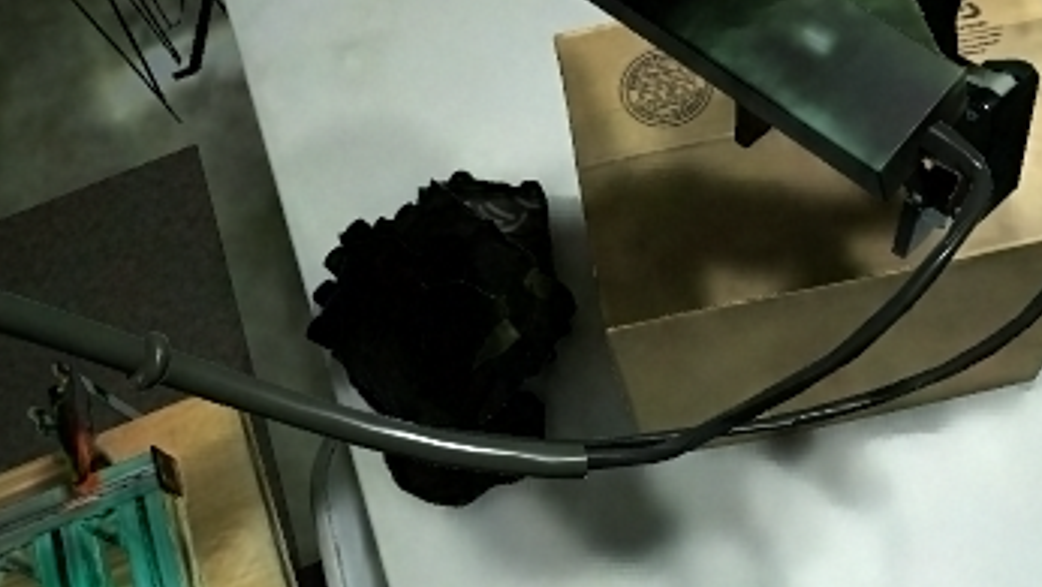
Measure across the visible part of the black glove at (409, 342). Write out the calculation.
Real size ≈ 9.5 cm
Endpoints: (374, 397), (447, 283)
Size in the image = sqrt((447 - 374)^2 + (397 - 283)^2) = 135 px
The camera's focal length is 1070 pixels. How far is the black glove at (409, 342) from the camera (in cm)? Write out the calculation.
Depth = focal length * real size / size in the image = 1070 * 9.5 / 135 = 75.3 cm
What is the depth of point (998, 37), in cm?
56.7
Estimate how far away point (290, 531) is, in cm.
167.9
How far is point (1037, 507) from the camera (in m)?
0.70
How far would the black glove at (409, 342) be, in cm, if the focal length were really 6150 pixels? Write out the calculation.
Depth = focal length * real size / size in the image = 6150 * 9.5 / 135 = 432.8 cm
